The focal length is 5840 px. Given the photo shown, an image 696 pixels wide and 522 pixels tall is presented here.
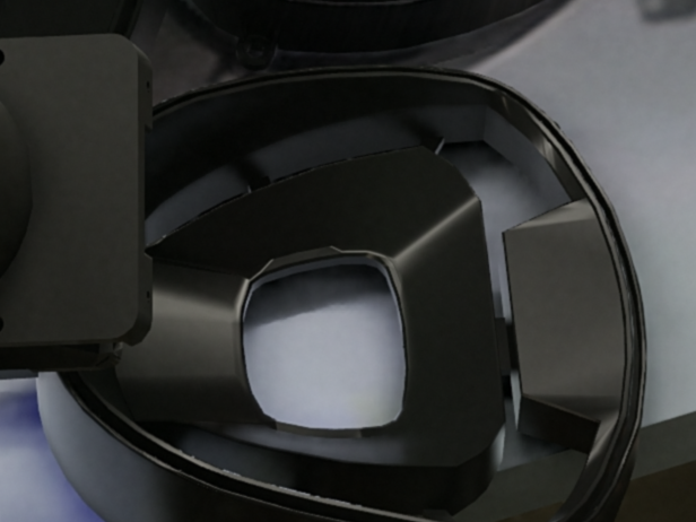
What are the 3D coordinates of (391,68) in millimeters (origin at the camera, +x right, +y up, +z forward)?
(10, 45, 1377)

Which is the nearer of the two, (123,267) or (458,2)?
(123,267)

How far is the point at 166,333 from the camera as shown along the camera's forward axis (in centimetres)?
135.4

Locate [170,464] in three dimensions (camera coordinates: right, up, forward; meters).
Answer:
(-0.040, -0.046, 1.311)

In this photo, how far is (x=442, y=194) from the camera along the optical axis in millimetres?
1369

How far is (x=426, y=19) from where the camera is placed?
1.410 metres

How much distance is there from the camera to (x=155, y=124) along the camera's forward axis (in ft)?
4.436

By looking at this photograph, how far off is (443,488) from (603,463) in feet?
0.122

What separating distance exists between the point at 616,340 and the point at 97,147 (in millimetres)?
176

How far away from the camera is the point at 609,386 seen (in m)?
1.346

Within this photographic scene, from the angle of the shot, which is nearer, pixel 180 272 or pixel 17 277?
pixel 17 277

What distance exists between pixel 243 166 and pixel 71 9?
5.8 cm

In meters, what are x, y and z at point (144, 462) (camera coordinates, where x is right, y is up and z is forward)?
(-0.046, -0.045, 1.309)

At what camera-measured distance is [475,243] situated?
4.468 feet

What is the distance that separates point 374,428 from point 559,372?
0.045 m

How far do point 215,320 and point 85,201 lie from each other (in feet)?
0.457

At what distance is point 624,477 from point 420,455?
4.8 centimetres

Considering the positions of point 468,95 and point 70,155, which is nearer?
point 70,155

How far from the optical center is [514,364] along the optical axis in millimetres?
1353

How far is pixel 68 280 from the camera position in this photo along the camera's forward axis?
1.223 meters

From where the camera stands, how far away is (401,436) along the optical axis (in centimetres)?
134.3
